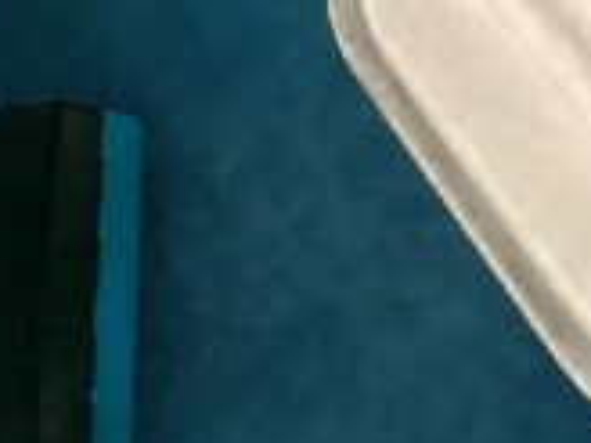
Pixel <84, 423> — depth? About 230 mm
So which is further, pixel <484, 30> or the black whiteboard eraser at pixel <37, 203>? The black whiteboard eraser at pixel <37, 203>
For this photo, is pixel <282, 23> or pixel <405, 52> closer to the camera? Pixel <405, 52>
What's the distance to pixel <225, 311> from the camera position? About 226 mm
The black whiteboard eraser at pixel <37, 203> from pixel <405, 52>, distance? About 131 mm
